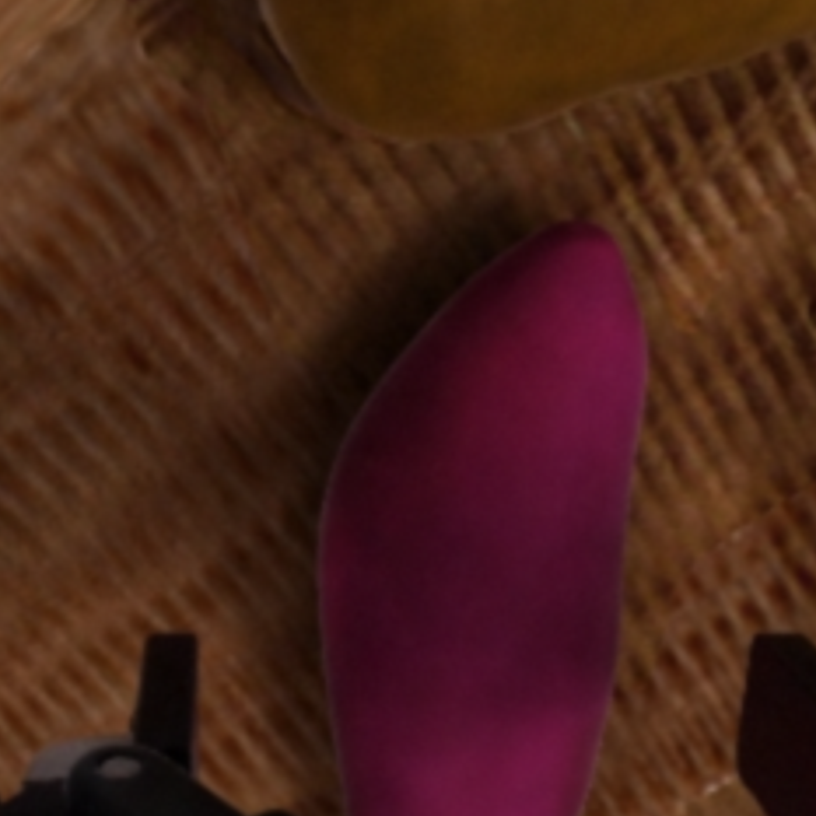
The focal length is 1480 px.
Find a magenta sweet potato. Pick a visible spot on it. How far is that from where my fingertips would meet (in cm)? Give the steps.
Where the fingertips would meet: at (469, 673), depth ≈ 21.2 cm
Magenta sweet potato: at (506, 716), depth ≈ 21.3 cm
Ahead = object depth - fingertip depth = 21.3 - 21.2 = 0.1 cm
Right of the fingertips ≈ 0.5 cm
Down from the fingertips ≈ 0.6 cm
Distance = √(ahead² + right² + down²) = √(0.1² + 0.5² + 0.6²) = 0.8 cm
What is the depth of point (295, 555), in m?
0.240
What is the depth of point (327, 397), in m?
0.230
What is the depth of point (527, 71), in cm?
16.9
